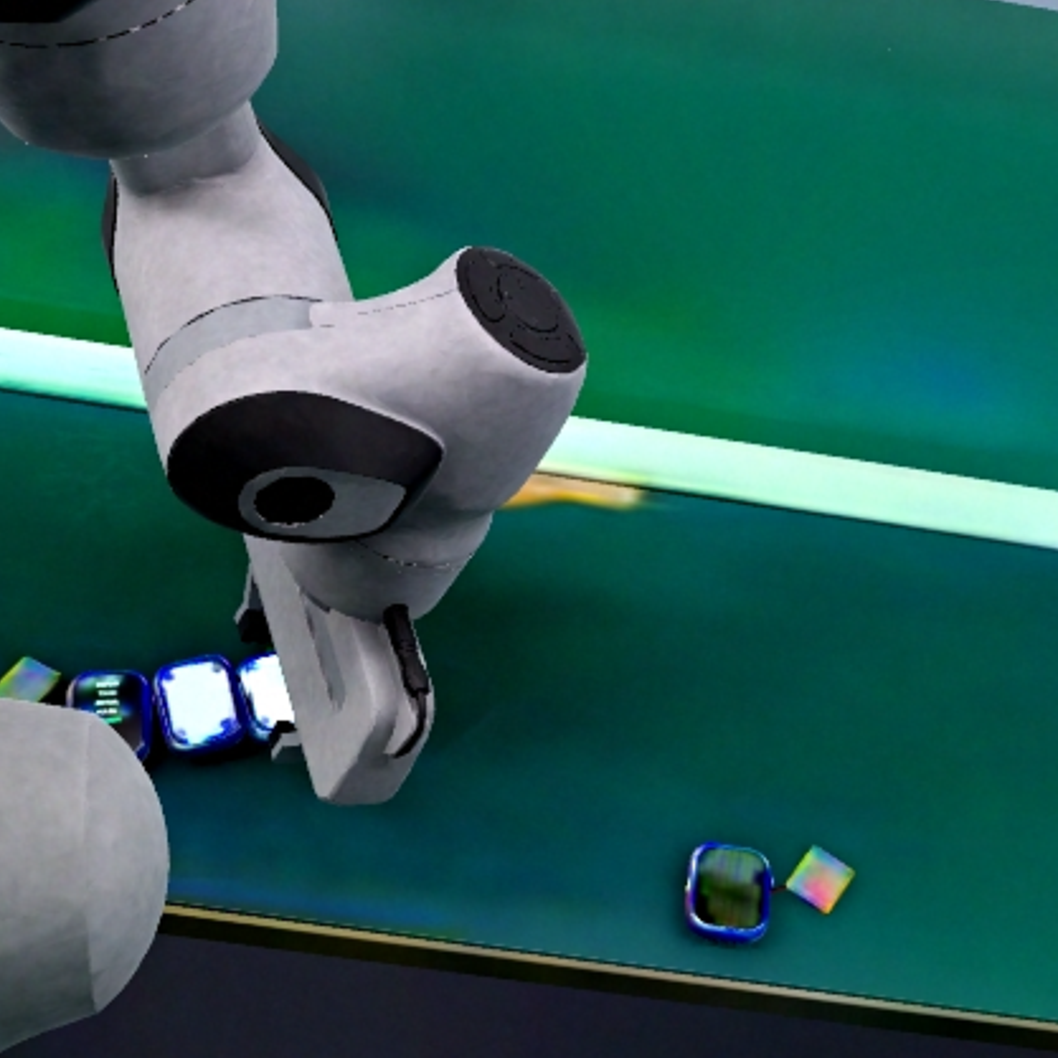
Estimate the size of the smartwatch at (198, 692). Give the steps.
True size ≈ 5.0 cm
Edges: (190, 659), (212, 750)
Size in pixels = √((212 - 190)² + (750 - 659)²) = 94 px
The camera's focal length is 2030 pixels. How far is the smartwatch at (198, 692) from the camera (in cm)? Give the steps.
Distance from the camera = focal length · true size / size in pixels = 2030 · 5.0 / 94 = 108.0 cm
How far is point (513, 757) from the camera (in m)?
1.066
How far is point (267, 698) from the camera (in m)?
1.046
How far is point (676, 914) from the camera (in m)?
1.027
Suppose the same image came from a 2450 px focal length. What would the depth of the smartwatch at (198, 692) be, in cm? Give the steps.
Distance from the camera = focal length · true size / size in pixels = 2450 · 5.0 / 94 = 130.3 cm
